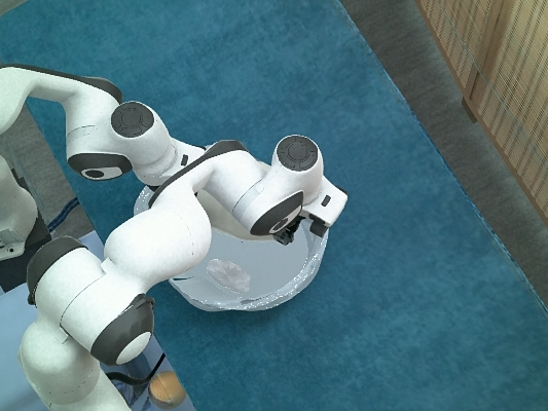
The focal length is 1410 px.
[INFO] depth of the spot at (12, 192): 2.70 m
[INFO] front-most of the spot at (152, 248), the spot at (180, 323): the spot at (152, 248)
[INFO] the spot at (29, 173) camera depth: 3.67 m
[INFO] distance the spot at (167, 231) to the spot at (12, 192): 0.70 m
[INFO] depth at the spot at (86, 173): 2.42 m
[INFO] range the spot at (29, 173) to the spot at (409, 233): 1.24 m
